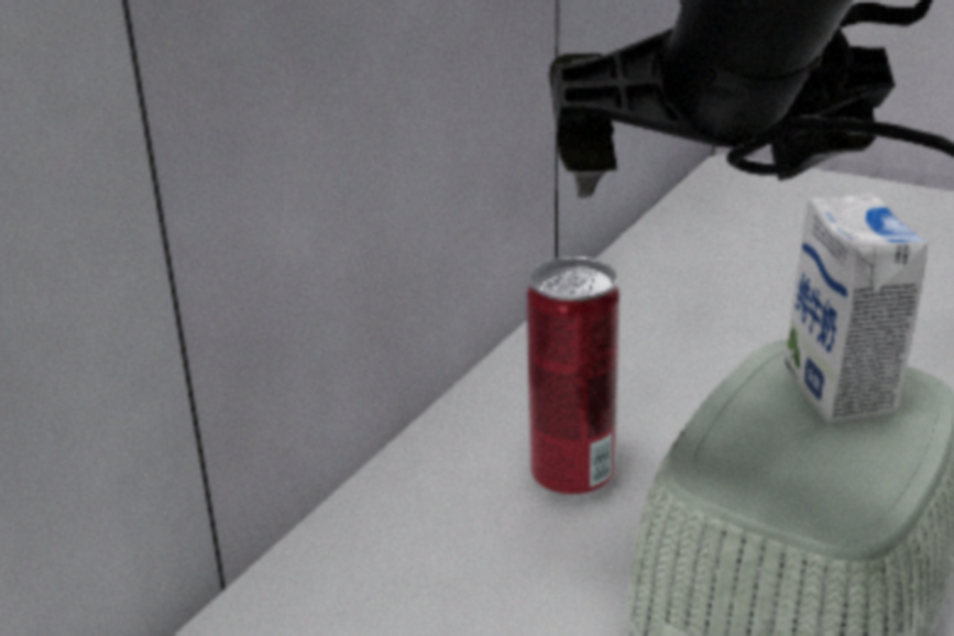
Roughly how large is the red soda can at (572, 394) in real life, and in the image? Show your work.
True span ≈ 15.2 cm
Opposite edges: (572, 257), (572, 498)
Span in pixels = 498 − 257 = 241 px
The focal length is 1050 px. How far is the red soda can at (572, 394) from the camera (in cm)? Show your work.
Distance from the camera = focal length × true span ÷ span in pixels = 1050 × 15.2 ÷ 241 = 66.2 cm
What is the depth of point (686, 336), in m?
0.859
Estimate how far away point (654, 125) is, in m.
0.433
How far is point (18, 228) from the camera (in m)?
0.436
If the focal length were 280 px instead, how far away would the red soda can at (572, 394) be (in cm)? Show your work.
Distance from the camera = focal length × true span ÷ span in pixels = 280 × 15.2 ÷ 241 = 17.7 cm
